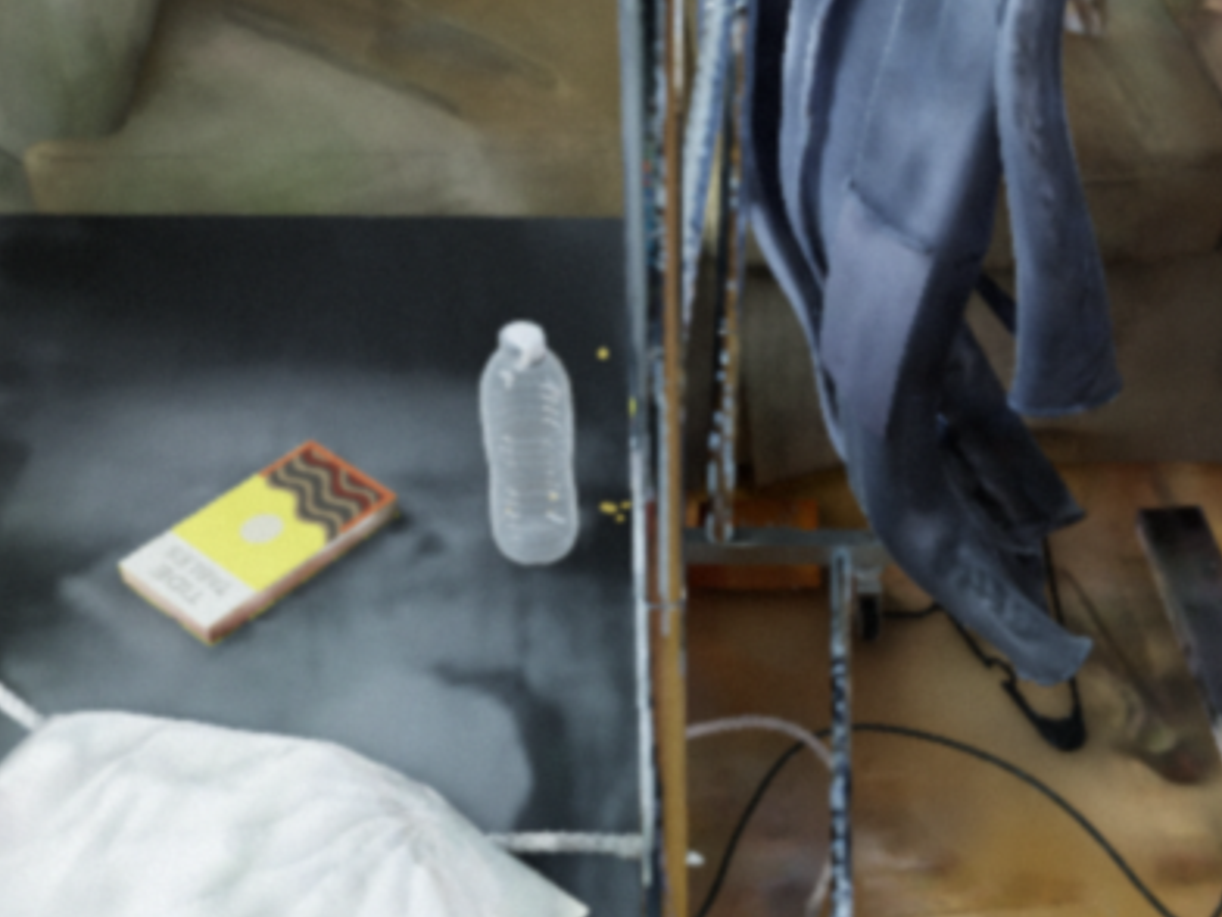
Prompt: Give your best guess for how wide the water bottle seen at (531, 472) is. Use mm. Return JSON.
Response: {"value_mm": 57}

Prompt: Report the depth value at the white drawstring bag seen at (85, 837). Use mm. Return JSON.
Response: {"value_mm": 1076}

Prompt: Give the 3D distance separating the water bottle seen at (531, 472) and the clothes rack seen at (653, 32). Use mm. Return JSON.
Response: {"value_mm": 615}

